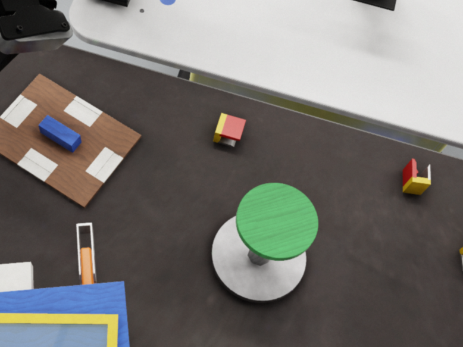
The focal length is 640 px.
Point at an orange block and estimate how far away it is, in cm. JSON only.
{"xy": [86, 269], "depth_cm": 57.0}
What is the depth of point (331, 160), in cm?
69.9
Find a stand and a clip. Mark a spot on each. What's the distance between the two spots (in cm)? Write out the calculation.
Stand: pixel (263, 271), depth: about 63.6 cm
Clip: pixel (412, 181), depth: about 66.3 cm
Offset across the image: about 18.3 cm
Depth offset = 66.3 - 63.6 = 2.7 cm
Distance = sqrt(offset across the image^2 + depth offset^2) = sqrt(18.3^2 + 2.7^2) = 18.5 cm
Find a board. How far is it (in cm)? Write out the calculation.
Pixel: (42, 148)
Edge pixels: (10, 105), (113, 172)
Span in pixels = sqrt((113 - 10)^2 + (172 - 105)^2) = 123 px
Real span: about 14.0 cm
Depth = focal length * real span / span in pixels = 640 * 14.0 / 123 = 72.8 cm
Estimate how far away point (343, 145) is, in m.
0.707
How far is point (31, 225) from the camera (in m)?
0.654
